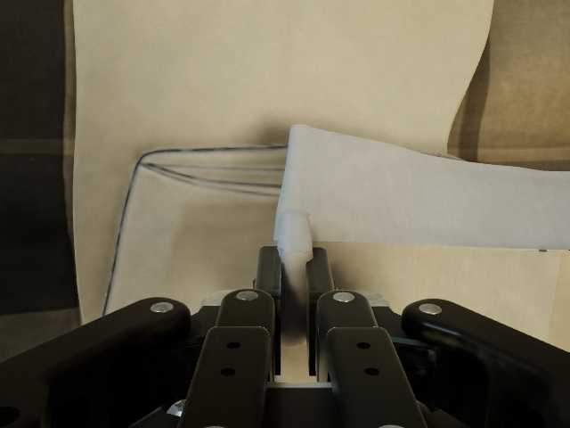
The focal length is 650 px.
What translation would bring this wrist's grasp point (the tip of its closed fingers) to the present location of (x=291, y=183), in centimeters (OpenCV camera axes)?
(0.0, -2.9, 1.4)

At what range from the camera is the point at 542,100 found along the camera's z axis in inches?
11.68

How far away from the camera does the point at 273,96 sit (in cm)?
26.9

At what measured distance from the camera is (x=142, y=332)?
0.429 feet

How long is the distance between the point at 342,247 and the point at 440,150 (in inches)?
3.99

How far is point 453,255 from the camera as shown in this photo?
0.664ft

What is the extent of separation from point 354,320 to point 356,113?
6.05 inches

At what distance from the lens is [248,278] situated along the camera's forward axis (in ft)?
0.828

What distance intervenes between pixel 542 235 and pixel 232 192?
0.113m

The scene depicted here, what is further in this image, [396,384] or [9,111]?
[9,111]

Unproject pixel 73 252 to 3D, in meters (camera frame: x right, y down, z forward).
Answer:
(-0.090, 0.016, 0.278)

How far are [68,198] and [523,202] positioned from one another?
17.9 centimetres

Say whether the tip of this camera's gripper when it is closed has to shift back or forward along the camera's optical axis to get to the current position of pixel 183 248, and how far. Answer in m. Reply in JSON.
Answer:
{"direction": "forward", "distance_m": 0.057}

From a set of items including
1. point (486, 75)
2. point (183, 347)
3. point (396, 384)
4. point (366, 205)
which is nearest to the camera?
point (396, 384)

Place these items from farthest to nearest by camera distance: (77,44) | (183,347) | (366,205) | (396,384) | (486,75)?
(486,75) → (77,44) → (366,205) → (183,347) → (396,384)

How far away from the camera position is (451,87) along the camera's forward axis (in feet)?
0.901

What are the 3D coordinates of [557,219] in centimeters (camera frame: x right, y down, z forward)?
(9.0, 0.2, 21.6)

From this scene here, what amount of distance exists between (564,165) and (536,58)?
0.172ft

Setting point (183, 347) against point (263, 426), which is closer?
point (263, 426)

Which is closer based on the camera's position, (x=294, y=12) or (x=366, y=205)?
(x=366, y=205)

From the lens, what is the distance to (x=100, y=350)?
12.3cm

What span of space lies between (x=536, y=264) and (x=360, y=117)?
10.1 cm

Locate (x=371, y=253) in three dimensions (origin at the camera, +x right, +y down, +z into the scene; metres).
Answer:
(0.026, 0.012, 0.199)

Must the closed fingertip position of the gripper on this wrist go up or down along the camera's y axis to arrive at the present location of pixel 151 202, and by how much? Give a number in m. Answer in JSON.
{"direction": "up", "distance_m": 0.024}

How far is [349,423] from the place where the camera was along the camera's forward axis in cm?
9.4

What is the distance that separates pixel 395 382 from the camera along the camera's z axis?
0.341 ft

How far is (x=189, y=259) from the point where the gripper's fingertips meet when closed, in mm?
70
